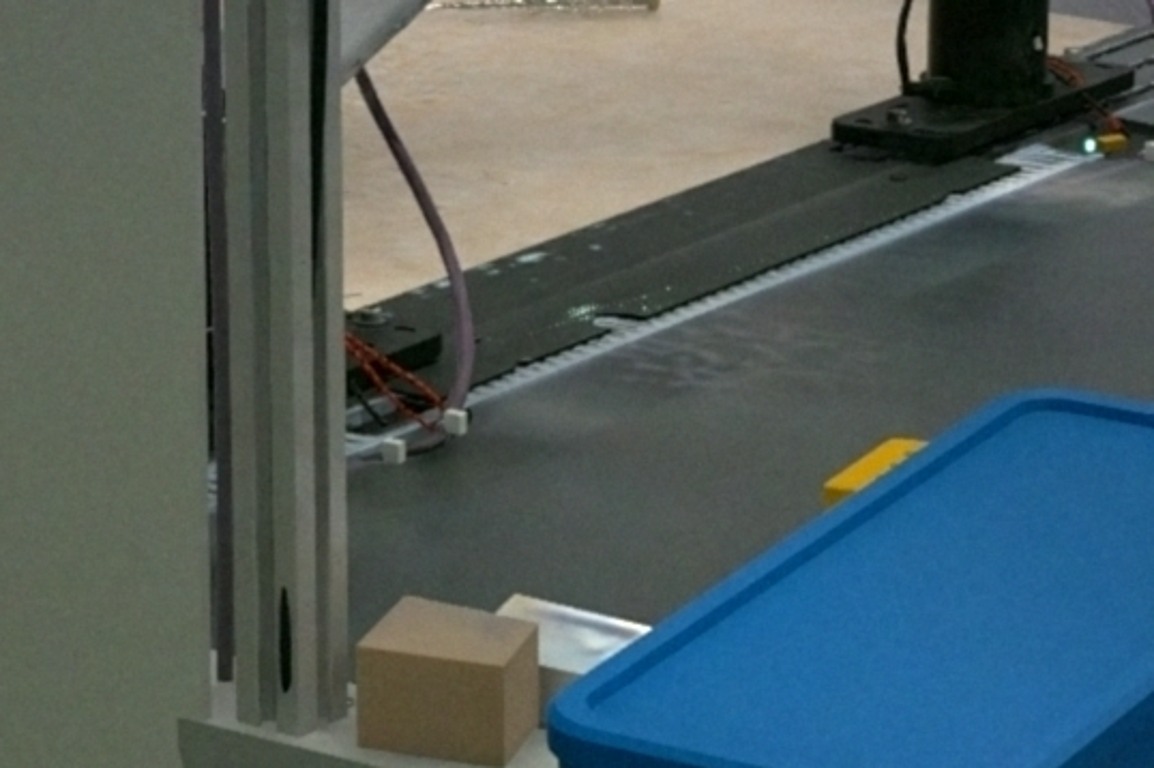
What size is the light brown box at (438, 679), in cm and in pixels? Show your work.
Physical size ≈ 6.8 cm
Endpoints: (356, 667), (538, 695)
Apparent size = √((538 - 356)² + (695 - 667)²) = 184 px
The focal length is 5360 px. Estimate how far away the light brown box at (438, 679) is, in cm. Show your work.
Distance = focal length · physical size / apparent size = 5360 · 6.8 / 184 = 198.1 cm
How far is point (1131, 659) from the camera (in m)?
1.64
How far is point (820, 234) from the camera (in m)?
2.56
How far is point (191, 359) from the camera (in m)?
1.89
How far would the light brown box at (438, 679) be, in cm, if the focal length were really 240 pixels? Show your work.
Distance = focal length · physical size / apparent size = 240 · 6.8 / 184 = 8.9 cm
